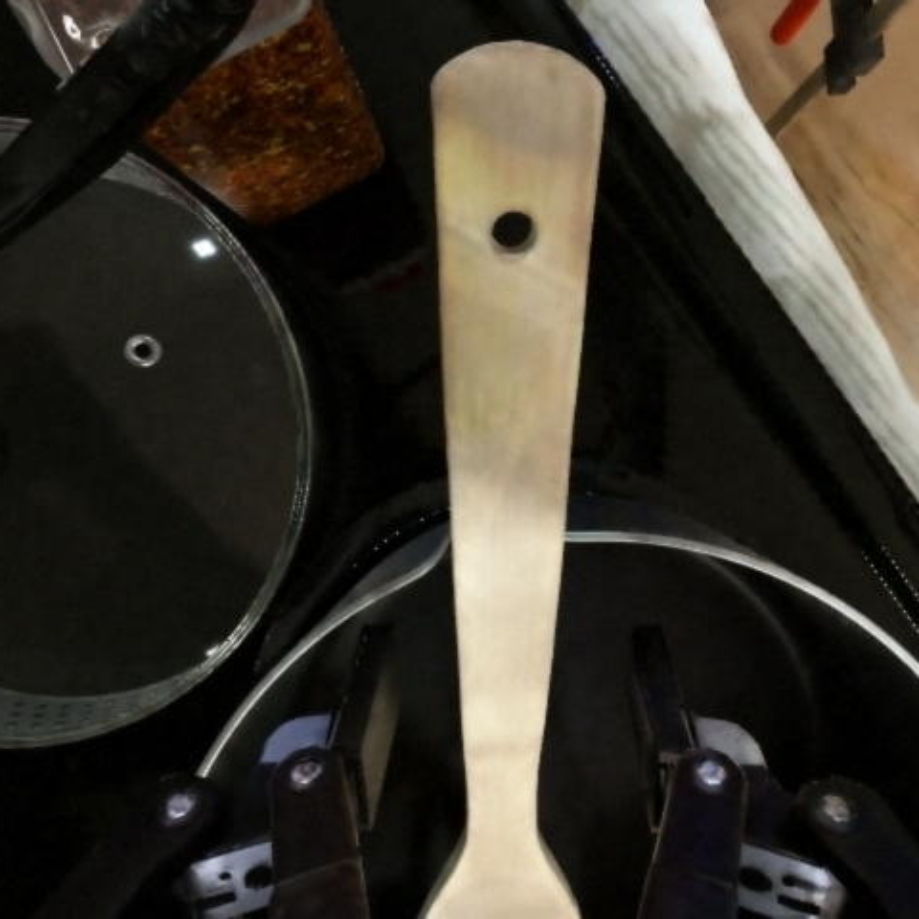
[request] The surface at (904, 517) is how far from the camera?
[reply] ~247 millimetres
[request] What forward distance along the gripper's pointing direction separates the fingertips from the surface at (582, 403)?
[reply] ~111 millimetres
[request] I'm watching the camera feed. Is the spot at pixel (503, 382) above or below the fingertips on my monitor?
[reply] above
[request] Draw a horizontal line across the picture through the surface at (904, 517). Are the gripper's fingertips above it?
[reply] no
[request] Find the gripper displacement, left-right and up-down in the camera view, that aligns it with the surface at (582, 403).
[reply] 25 millimetres right; 24 millimetres up
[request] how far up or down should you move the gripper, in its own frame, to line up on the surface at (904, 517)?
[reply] 14 millimetres down
